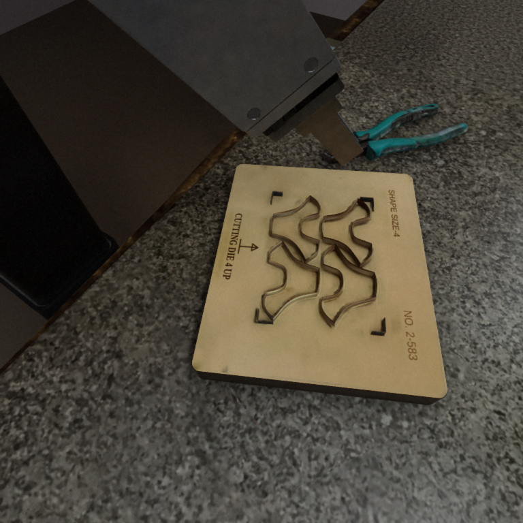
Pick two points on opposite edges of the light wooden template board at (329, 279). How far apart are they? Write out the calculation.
True span ≈ 17.0 cm
Opposite edges: (213, 266), (431, 291)
Span in the image = √((431 - 213)² + (291 - 266)²) = 219 px
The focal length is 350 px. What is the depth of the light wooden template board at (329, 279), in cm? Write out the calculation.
Distance from the camera = focal length · true span / span in the image = 350 · 17.0 / 219 = 27.2 cm
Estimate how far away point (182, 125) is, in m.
1.962
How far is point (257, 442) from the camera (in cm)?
23.3
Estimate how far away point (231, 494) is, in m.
0.217
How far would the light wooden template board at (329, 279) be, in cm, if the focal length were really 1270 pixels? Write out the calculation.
Distance from the camera = focal length · true span / span in the image = 1270 · 17.0 / 219 = 98.6 cm
